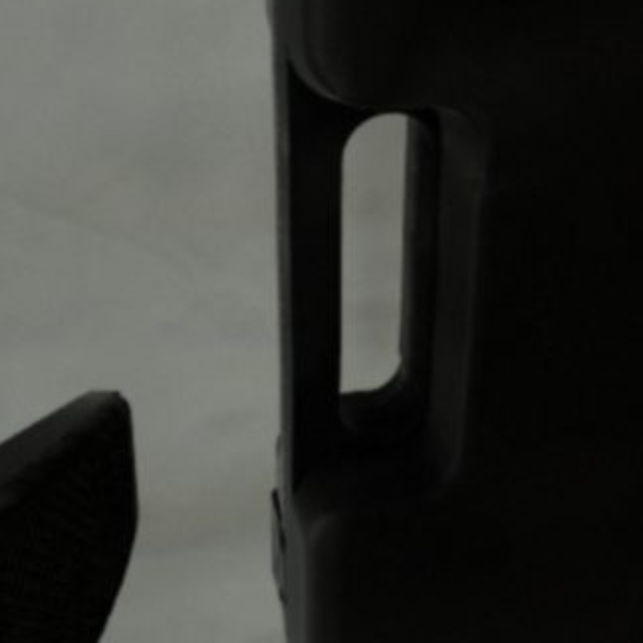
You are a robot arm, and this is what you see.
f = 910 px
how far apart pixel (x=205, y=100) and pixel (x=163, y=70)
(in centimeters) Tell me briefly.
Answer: Straight-line distance, pixel (x=205, y=100) to pixel (x=163, y=70): 2.9 centimetres.
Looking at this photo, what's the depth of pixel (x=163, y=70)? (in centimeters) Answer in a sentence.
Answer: The z-distance from the camera to pixel (x=163, y=70) is 51.1 centimetres.
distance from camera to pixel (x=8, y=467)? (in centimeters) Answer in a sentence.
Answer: The scene depth at pixel (x=8, y=467) is 9.9 centimetres.
